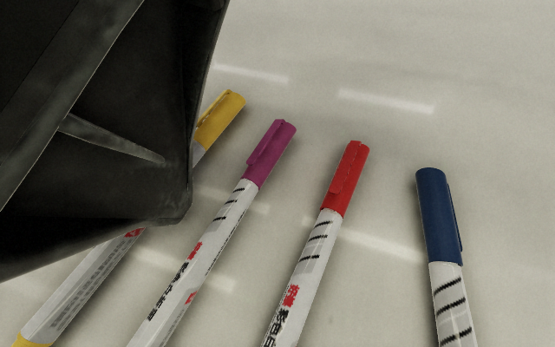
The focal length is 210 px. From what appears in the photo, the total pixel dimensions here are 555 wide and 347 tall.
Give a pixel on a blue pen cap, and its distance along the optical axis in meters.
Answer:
(436,194), 0.092 meters

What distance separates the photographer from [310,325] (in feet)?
0.265

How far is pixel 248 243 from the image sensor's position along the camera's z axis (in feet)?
0.315

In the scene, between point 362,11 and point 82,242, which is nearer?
point 82,242

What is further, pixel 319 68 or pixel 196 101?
pixel 319 68

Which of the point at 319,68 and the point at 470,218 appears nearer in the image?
the point at 470,218

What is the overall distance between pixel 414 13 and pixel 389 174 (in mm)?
176

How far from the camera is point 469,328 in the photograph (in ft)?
0.230

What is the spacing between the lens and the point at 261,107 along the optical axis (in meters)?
0.138

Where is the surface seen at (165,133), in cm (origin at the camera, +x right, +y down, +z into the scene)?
(-3.4, -1.2, 6.6)

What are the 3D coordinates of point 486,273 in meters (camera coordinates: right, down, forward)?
(0.086, 0.041, 0.088)

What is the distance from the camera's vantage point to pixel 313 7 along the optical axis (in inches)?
7.93

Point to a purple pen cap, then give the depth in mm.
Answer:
(269, 151), 106 mm

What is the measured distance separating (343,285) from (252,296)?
0.037 m

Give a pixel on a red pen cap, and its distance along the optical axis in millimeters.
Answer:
(341, 187), 92 millimeters

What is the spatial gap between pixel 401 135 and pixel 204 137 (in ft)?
0.363

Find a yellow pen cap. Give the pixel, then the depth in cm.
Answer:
[221, 120], 12.0 cm

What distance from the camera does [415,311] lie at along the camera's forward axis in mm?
82

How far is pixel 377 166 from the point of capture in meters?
0.114

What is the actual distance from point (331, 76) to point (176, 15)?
0.121 meters

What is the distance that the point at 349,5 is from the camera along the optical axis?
0.201 m
